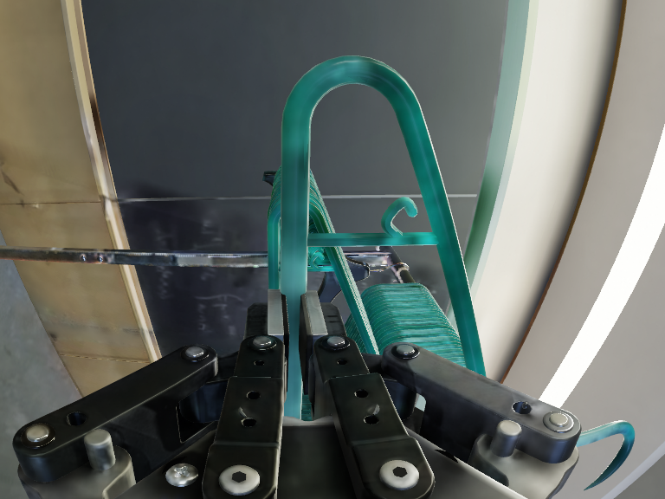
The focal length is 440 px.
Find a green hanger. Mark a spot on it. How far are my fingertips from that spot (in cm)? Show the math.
Where the fingertips would meet: pixel (290, 312), depth ~ 16.3 cm
Green hanger: pixel (410, 110), depth ~ 13.7 cm
Forward = object depth - fingertip depth = 13.7 - 16.3 = -2.6 cm
Right of the fingertips ~ 3.8 cm
Down from the fingertips ~ -7.1 cm
Straight-line distance = sqrt(forward**2 + right**2 + down**2) = sqrt((-2.6)**2 + 3.8**2 + (-7.1)**2) = 8.5 cm
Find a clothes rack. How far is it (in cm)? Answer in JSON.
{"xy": [174, 259], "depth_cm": 82.2}
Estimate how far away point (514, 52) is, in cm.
136.8
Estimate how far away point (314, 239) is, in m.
0.15
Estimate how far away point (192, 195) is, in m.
1.75
